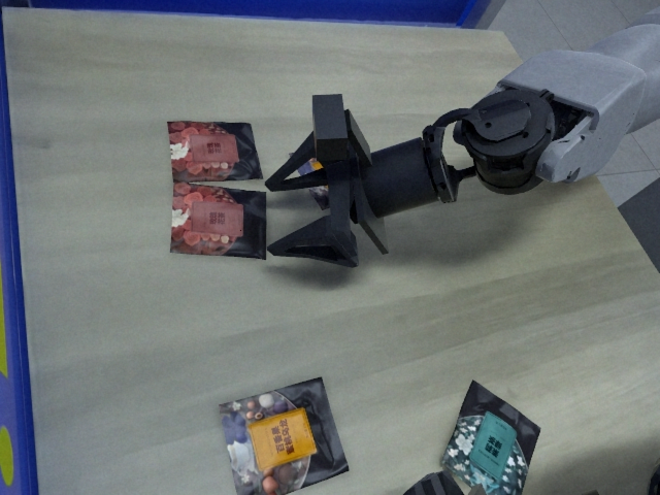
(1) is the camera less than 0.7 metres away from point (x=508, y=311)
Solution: Yep.
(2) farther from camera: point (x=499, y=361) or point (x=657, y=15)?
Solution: Point (x=657, y=15).
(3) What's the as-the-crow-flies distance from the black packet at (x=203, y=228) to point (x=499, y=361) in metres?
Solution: 0.328 metres.
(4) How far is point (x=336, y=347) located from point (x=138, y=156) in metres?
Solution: 0.275 metres.
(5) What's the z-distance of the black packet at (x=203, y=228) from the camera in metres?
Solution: 0.482 metres.
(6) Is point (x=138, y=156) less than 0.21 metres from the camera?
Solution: Nope.
